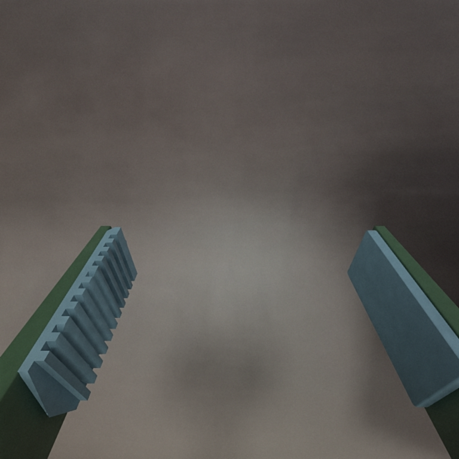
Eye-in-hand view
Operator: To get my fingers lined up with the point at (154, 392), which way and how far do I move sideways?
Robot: Left: 13.3 cm
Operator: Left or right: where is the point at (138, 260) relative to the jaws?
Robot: Left
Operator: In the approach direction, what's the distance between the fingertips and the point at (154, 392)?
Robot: 8.2 cm
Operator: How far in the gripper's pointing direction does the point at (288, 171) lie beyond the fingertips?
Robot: 38.2 cm
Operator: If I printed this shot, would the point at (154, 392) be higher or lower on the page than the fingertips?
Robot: Lower
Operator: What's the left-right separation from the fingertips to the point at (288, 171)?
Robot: Right: 11.3 cm
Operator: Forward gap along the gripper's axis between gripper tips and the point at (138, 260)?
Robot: 25.6 cm
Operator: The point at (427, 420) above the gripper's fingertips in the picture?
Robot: No
